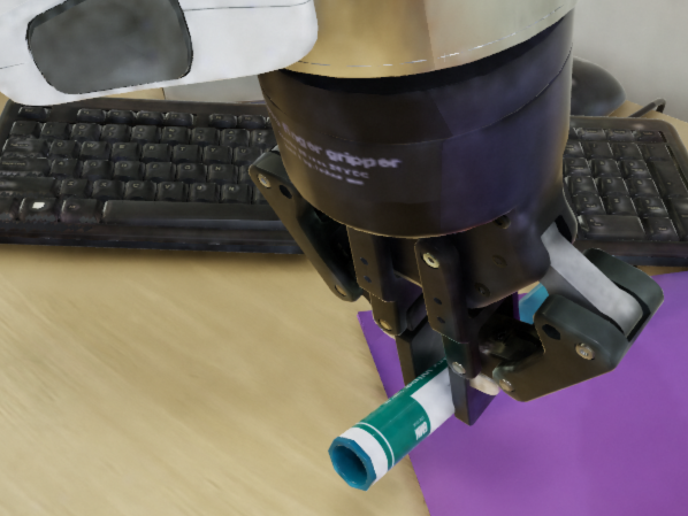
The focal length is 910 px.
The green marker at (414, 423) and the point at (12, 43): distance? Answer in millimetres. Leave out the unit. 190
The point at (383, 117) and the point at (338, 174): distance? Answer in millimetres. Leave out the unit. 23
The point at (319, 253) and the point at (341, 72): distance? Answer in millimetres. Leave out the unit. 134
